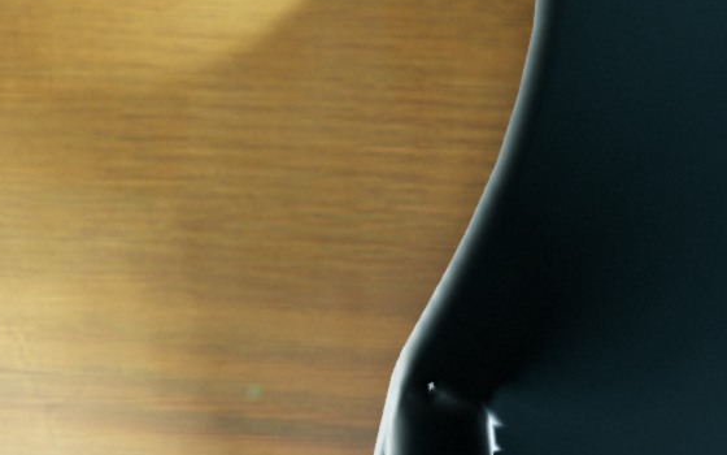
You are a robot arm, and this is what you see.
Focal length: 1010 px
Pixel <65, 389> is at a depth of 13.5 centimeters.
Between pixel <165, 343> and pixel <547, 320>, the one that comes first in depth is pixel <547, 320>.
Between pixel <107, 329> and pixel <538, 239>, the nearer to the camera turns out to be pixel <538, 239>.
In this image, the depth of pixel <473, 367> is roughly 9.0 centimeters.
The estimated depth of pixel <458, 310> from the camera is 9.6 centimeters.
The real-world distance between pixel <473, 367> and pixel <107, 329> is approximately 6.3 centimeters.
